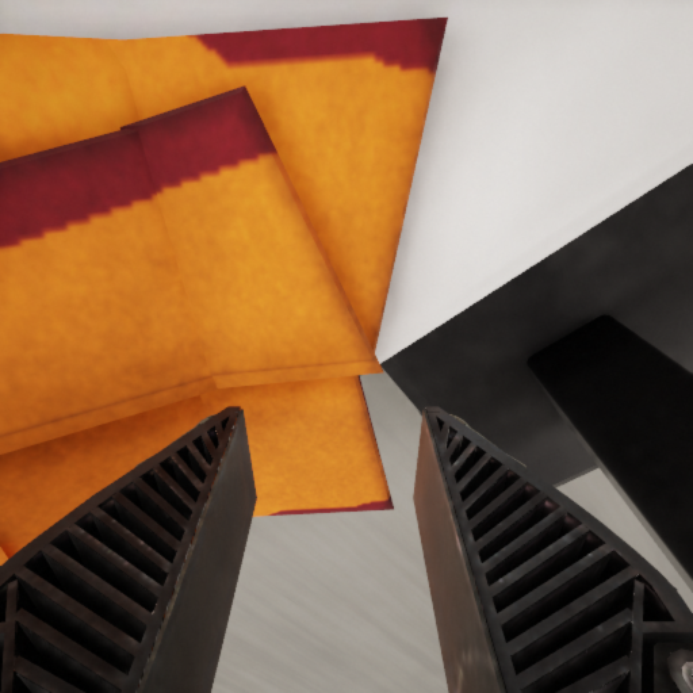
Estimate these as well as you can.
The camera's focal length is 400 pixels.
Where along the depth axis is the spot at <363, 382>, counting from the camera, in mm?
1047 millimeters
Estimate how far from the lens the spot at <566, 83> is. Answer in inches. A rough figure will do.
4 inches
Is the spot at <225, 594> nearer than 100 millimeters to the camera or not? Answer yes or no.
Yes
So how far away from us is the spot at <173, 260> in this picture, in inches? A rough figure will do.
4 inches
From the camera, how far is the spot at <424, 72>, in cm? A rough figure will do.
9 centimeters
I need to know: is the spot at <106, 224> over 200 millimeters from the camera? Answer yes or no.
No
